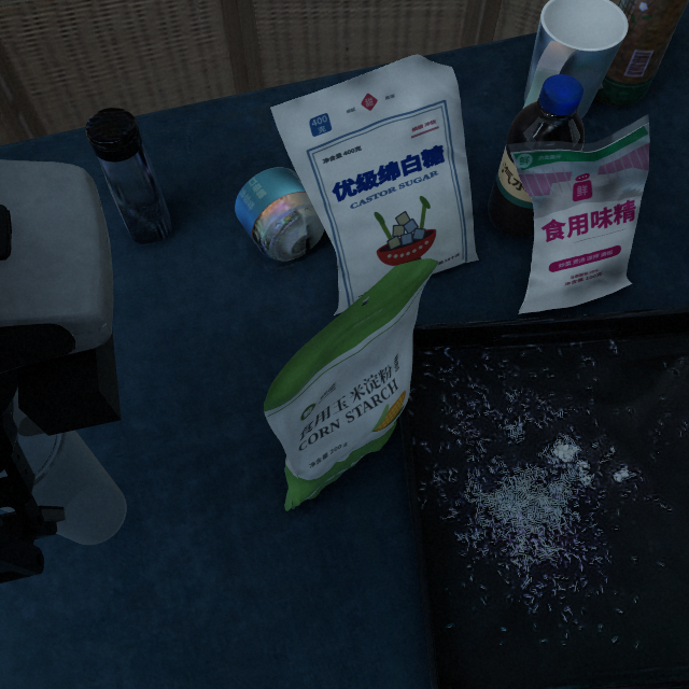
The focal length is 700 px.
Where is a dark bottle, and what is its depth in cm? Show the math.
Location: (124, 186)
Edge pixels: (116, 203), (160, 187)
Span in the image = sqrt((160 - 116)**2 + (203 - 187)**2) = 47 px
Physical span ~ 4.1 cm
Depth = focal length * physical span / span in the image = 700 * 4.1 / 47 = 61.1 cm
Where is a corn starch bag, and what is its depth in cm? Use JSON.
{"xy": [350, 382], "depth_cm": 44.4}
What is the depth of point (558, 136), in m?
0.54
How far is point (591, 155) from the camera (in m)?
0.51
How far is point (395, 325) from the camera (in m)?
0.43
